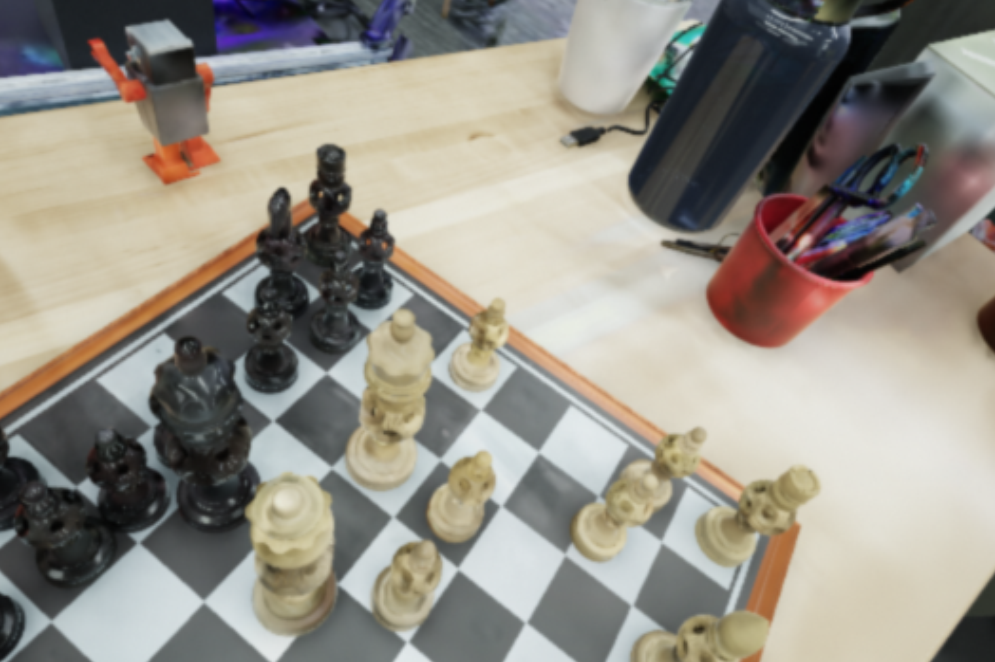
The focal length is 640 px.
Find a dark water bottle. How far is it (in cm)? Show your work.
Pixel: (756, 50)
Opposite edges: (708, 21), (807, 106)
Apparent size = sqrt((807 - 708)^2 + (106 - 21)^2) = 130 px
Actual size: about 9.0 cm
Distance = focal length * actual size / apparent size = 640 * 9.0 / 130 = 44.3 cm
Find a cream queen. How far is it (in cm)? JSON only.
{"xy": [295, 549], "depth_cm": 20.9}
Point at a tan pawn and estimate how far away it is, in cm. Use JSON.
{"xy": [445, 516], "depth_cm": 30.6}
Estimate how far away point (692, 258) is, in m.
0.523
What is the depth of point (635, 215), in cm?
54.0
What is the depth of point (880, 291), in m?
0.559
